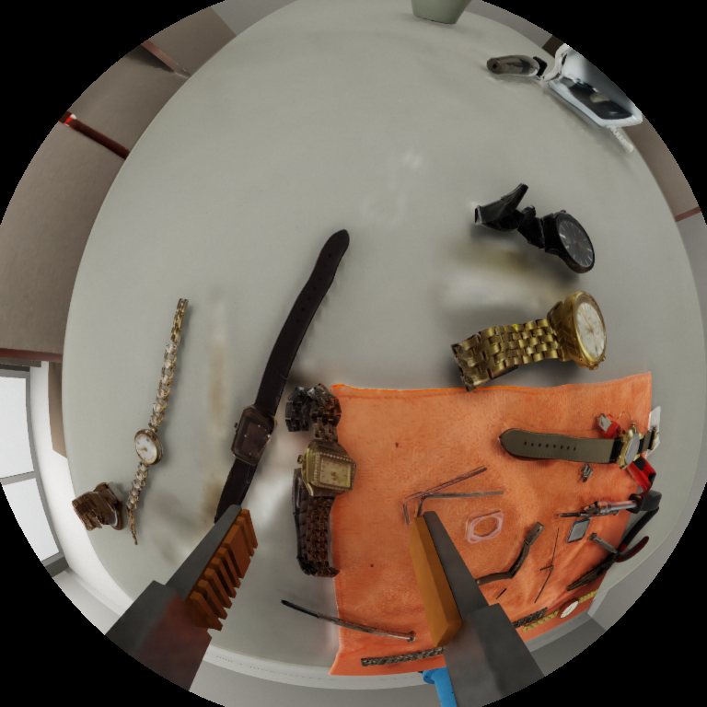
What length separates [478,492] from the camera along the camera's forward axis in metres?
0.119

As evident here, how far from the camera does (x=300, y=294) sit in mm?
128

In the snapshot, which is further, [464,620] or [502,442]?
[502,442]

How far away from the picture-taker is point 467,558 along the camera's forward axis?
0.372 ft

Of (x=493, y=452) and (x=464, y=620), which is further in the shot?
(x=493, y=452)

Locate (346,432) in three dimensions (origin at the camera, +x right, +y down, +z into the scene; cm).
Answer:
(-0.3, 3.8, 12.1)

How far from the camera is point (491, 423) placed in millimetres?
122

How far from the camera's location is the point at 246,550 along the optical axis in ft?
0.185

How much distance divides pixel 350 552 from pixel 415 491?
5.2cm

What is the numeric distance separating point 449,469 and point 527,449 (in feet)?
0.160

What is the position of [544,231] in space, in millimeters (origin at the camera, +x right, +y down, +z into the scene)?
(123, -78, 122)

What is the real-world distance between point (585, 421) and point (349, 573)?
182 millimetres

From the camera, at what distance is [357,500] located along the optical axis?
118 millimetres

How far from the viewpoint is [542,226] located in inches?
4.82

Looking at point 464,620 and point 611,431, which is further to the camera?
point 611,431

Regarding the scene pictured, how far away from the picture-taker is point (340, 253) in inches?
5.13

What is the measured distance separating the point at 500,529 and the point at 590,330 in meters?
0.129
